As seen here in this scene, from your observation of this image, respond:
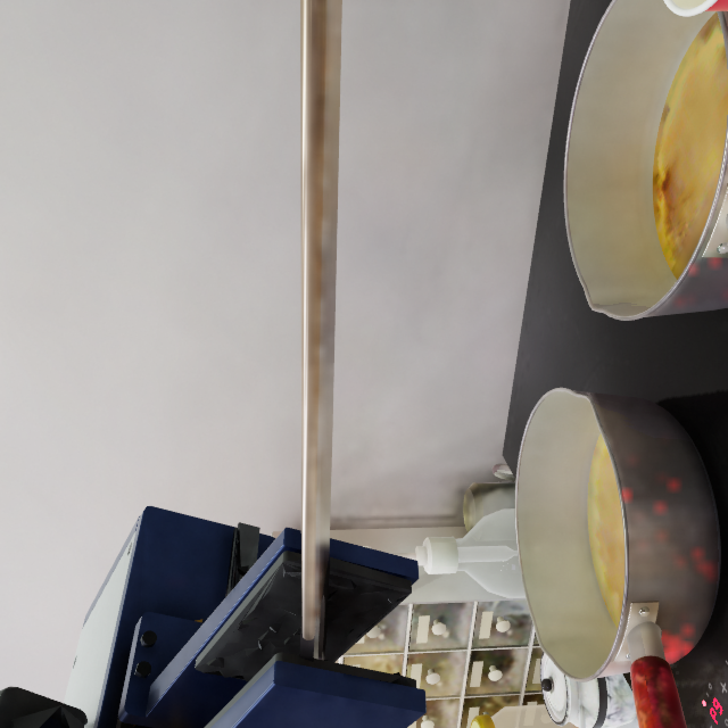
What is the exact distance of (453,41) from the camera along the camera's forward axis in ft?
2.879

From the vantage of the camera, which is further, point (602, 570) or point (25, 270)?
point (25, 270)

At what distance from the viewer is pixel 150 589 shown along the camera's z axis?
23.2 centimetres

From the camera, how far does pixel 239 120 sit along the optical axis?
2.889ft

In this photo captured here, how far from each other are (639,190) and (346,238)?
386 millimetres

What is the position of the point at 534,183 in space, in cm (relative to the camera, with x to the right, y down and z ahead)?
(19.9, -21.1, 95.1)

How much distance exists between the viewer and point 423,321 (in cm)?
100.1

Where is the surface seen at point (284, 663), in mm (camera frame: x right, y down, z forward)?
(-12, 46, 126)

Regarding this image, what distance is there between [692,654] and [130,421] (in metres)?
0.680

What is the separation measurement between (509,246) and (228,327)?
1.149 feet

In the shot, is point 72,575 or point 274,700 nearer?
point 274,700

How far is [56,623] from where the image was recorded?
43.56 inches

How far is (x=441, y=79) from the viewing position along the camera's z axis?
2.924ft

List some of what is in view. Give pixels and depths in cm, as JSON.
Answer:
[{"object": "steel saucepan", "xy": [642, 484], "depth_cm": 55.2}, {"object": "ladle", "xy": [316, 135], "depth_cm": 6.5}]

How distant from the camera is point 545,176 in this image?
90.7cm

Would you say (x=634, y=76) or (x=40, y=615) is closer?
(x=634, y=76)

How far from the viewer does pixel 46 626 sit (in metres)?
1.106
